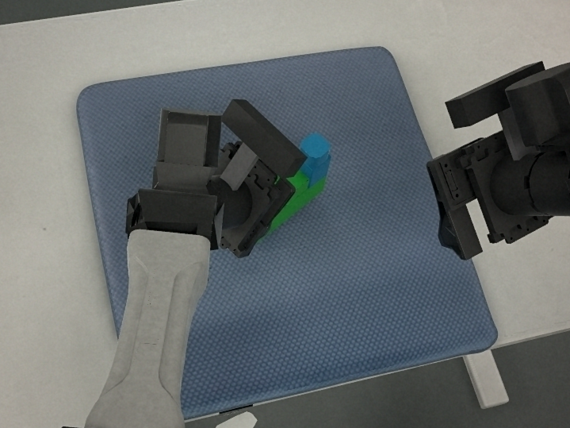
The blue block seen at (315,146) sits 84.5 cm from the camera.
Between the spot at pixel (228,111) and the spot at pixel (255,93), the one more in the foreground is the spot at pixel (228,111).
Checking the spot at pixel (136,5) against the spot at pixel (277,22), the farther from the camera turns out to be the spot at pixel (136,5).
The distance between the lens and the spot at pixel (235,213) is 74.0 cm.
In this image, the depth of the spot at pixel (506,28) is roughly 113.6 cm.
The camera sees the spot at pixel (52,29) at a depth of 105.0 cm.
